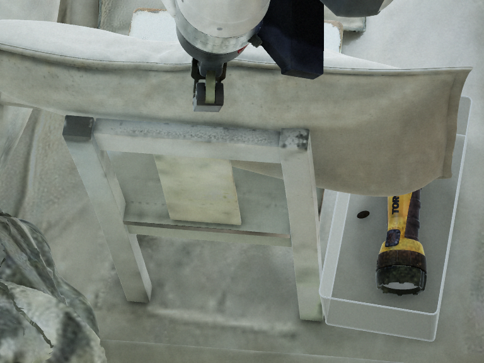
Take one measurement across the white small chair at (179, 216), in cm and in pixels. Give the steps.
Real size ~ 26.9 cm
Endpoints: (95, 212), (320, 225)
Size in pixels = sqrt((320 - 95)**2 + (225 - 212)**2) = 225 px
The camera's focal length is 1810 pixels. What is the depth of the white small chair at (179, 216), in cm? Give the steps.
Distance from the camera = focal length * real size / size in pixels = 1810 * 26.9 / 225 = 216.4 cm
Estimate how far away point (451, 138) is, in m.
2.095
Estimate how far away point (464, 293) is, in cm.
238.0
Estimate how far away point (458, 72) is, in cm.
186.7
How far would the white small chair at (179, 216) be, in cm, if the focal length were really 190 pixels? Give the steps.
Distance from the camera = focal length * real size / size in pixels = 190 * 26.9 / 225 = 22.7 cm
